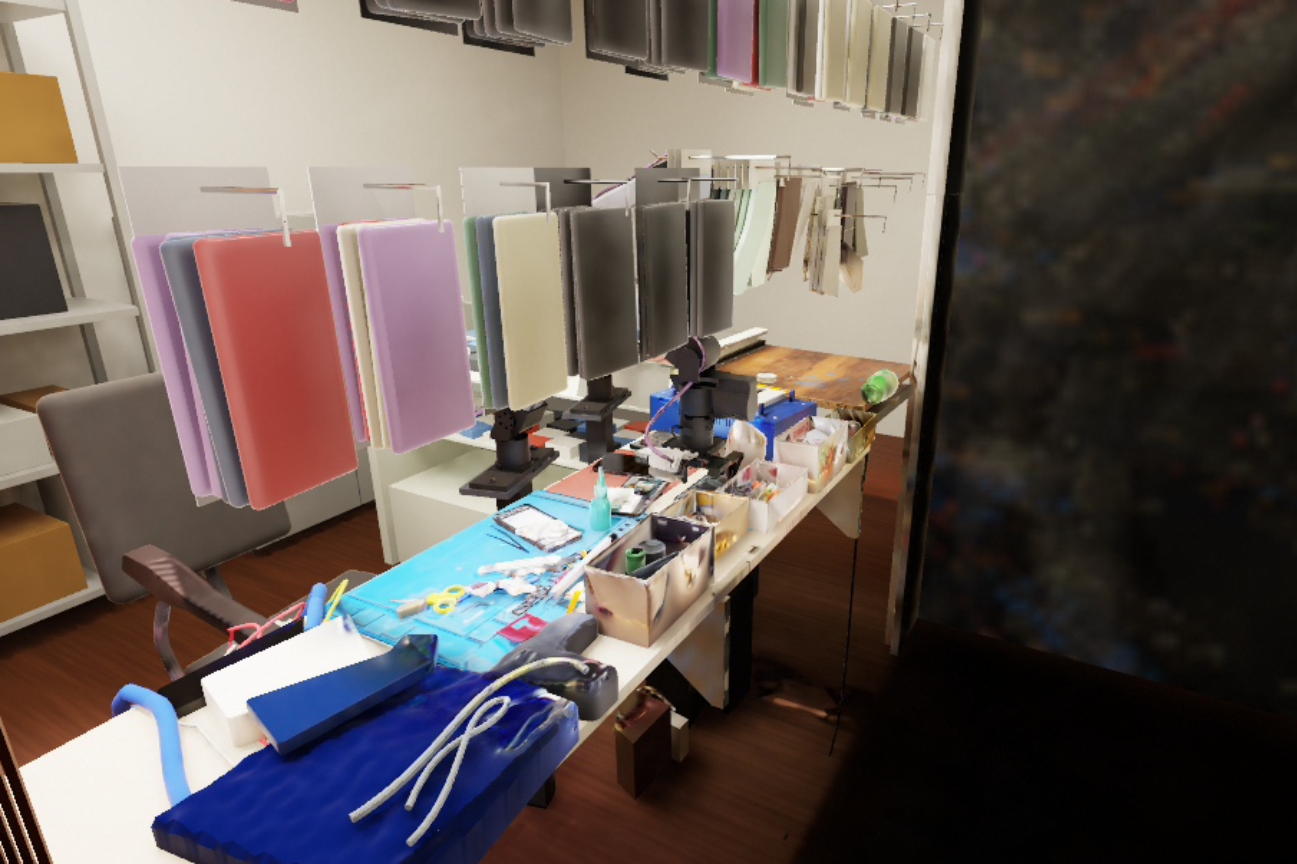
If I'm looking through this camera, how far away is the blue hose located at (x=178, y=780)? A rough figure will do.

71 cm

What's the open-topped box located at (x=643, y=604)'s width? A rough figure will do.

13 cm

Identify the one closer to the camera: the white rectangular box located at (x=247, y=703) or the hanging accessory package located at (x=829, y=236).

The white rectangular box

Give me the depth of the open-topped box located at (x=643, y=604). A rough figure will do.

92 cm

